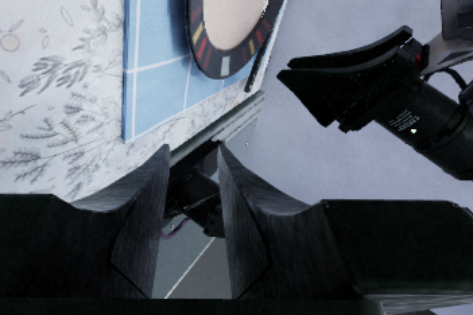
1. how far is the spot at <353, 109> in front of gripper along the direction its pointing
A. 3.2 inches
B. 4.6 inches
B
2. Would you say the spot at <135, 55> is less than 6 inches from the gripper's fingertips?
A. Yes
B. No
A
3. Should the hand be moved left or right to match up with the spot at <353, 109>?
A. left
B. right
B
